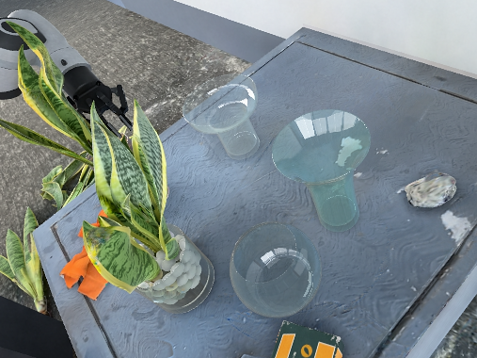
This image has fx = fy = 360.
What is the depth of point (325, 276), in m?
0.69
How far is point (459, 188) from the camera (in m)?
0.73
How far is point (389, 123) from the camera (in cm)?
89.6
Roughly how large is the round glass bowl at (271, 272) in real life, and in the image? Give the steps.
Real size ~ 17.0 cm
Opposite edges: (275, 221), (275, 317)
Size in the image = 317 - 221 = 96 px
